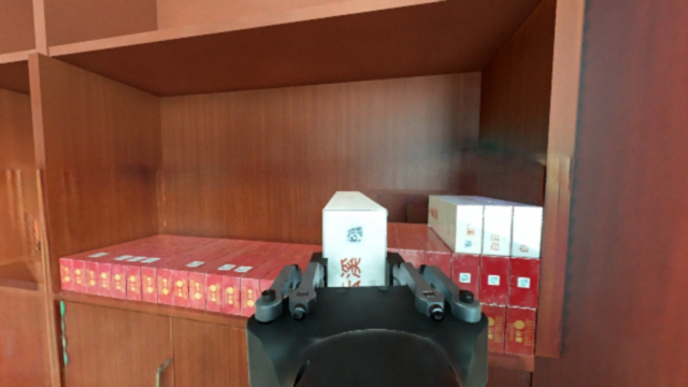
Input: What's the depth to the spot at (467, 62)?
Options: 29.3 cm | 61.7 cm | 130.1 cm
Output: 61.7 cm
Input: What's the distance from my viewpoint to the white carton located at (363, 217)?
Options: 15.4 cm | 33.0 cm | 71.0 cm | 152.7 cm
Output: 15.4 cm
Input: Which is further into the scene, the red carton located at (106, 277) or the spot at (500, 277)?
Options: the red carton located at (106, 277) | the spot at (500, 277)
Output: the red carton located at (106, 277)
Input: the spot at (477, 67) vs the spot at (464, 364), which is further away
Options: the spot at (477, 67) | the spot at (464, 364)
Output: the spot at (477, 67)
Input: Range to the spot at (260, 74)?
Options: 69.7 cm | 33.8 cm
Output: 69.7 cm
